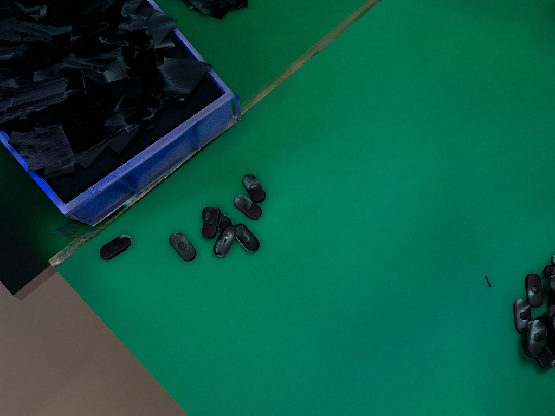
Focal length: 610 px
Question: How far does the blue crate at (153, 160) lie from the point of view of this shot?
1: 79 cm
2: 265 cm
3: 145 cm
4: 43 cm
Answer: 1

Question: distance camera the spot at pixel (227, 241)
1: 127 cm
2: 318 cm
3: 81 cm
4: 201 cm
Answer: 3

Question: If I'm looking through this camera, how far away is the spot at pixel (128, 175)?
1: 78 cm
2: 48 cm
Answer: 1

